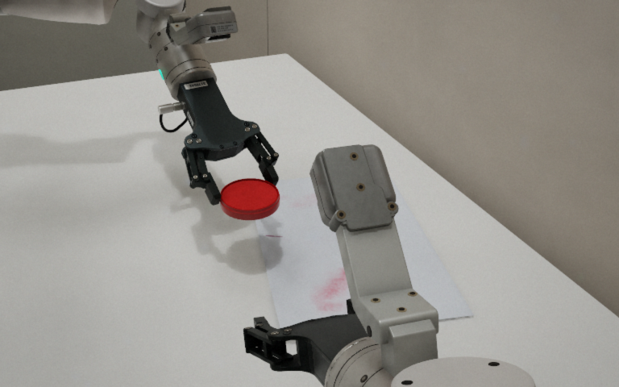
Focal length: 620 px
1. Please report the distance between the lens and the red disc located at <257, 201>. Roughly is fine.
It's about 26 inches away.
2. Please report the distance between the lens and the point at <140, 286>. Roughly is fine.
It's about 26 inches away.
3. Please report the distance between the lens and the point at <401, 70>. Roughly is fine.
It's about 37 inches away.
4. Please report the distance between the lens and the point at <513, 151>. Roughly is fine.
It's about 30 inches away.
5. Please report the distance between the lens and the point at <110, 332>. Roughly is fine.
It's about 24 inches away.
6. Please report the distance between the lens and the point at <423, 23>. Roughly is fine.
It's about 34 inches away.
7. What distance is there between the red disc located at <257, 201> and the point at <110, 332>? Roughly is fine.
Just about 8 inches.
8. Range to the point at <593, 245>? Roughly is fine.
About 27 inches.
